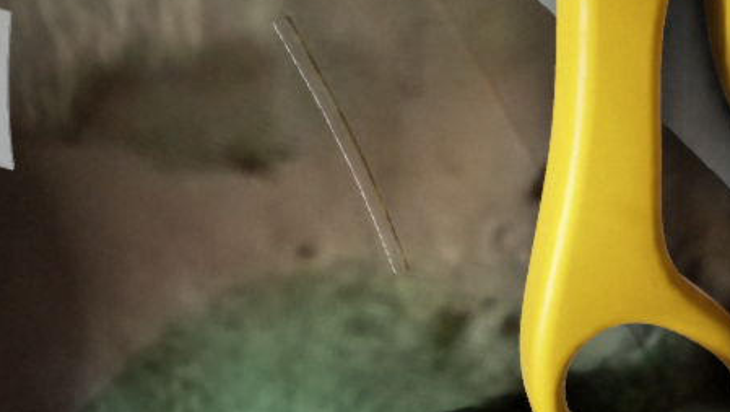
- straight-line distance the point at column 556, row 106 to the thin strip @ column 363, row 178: 0.027 metres
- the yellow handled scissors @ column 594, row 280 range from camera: 0.069 metres
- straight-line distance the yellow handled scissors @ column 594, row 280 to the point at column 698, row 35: 0.033 metres
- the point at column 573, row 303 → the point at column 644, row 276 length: 0.009 metres
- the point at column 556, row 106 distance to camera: 0.070 metres
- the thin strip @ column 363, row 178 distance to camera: 0.083 metres
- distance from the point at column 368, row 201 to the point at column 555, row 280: 0.028 metres
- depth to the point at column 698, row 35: 0.071 metres
